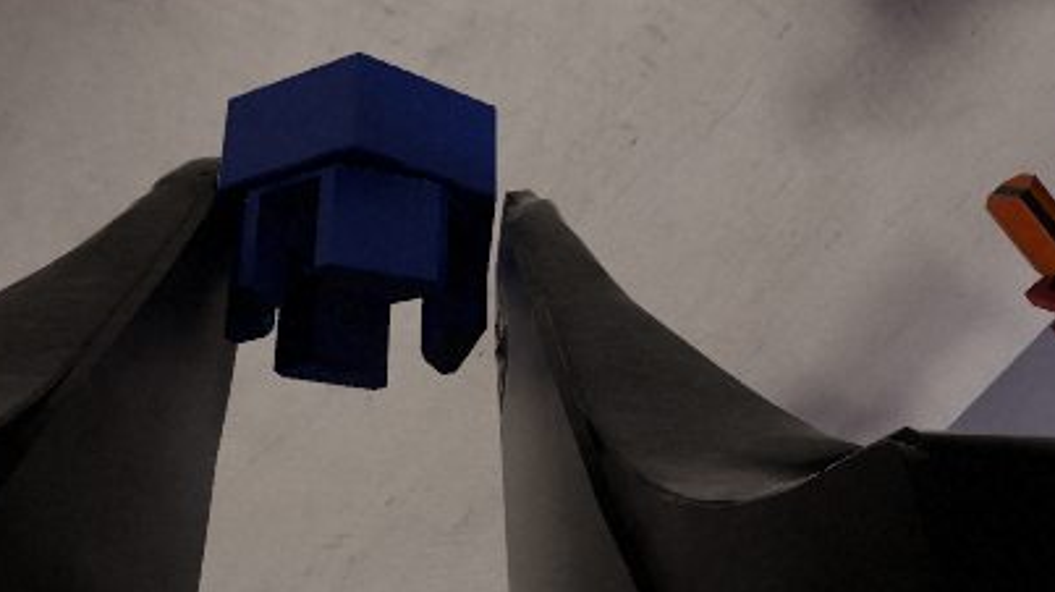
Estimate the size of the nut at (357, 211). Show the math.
Real size ≈ 3.7 cm
Edges: (357, 52), (357, 387)
Size in the image = 387 - 52 = 335 px
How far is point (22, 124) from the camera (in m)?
0.208
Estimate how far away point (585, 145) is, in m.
0.319
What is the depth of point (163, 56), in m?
0.216
